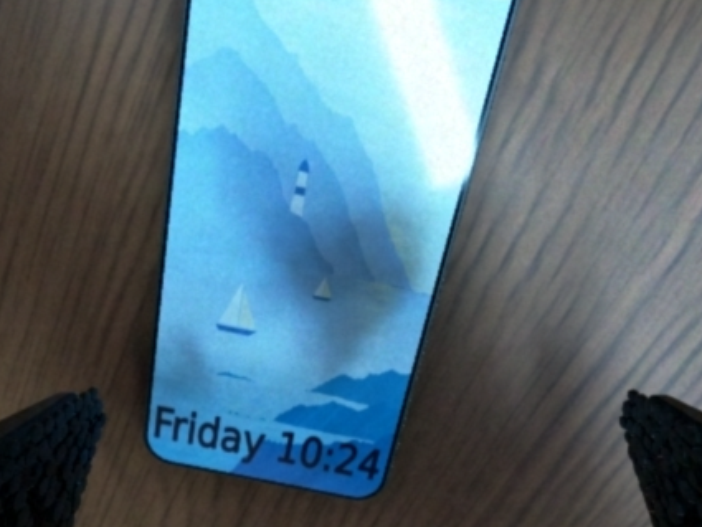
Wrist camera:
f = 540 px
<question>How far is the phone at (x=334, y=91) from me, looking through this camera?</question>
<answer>0.132 m</answer>
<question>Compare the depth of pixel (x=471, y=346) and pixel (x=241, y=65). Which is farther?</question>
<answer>pixel (x=471, y=346)</answer>
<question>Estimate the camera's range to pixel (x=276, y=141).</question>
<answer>0.136 m</answer>
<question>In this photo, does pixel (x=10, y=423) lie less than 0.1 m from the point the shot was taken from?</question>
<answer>yes</answer>
